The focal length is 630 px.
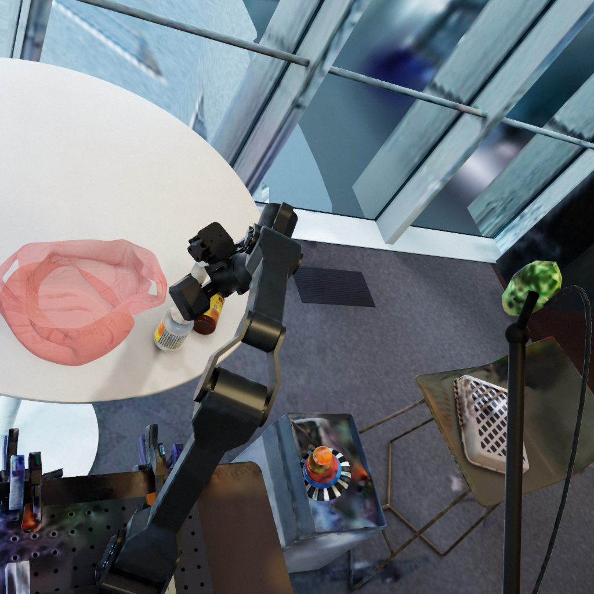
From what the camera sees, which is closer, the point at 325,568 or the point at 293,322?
the point at 325,568

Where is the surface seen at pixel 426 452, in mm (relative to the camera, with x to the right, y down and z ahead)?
(567, 682, 2783)

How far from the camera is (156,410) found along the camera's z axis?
229.6cm

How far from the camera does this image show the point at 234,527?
40.65 inches

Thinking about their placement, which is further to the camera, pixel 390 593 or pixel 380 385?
pixel 380 385

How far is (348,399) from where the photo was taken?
2.757m

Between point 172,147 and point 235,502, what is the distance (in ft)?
2.890

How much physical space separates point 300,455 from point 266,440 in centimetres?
14.2

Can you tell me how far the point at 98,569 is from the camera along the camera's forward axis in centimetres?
81.6

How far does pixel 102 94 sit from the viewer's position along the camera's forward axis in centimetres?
154.4

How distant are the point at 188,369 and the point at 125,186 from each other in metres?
0.467

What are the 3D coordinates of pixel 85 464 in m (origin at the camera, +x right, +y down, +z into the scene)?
(-0.684, 0.543, 2.049)

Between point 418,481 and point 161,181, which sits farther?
point 418,481

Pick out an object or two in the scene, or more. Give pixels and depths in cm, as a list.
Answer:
- red plastic bag (74, 297): 115.8 cm
- small pill bottle (171, 342): 115.7 cm

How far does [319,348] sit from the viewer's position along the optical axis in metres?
2.857

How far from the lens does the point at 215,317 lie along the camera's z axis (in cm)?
122.4

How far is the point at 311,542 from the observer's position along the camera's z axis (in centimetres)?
186.0

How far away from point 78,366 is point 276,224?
17.09 inches
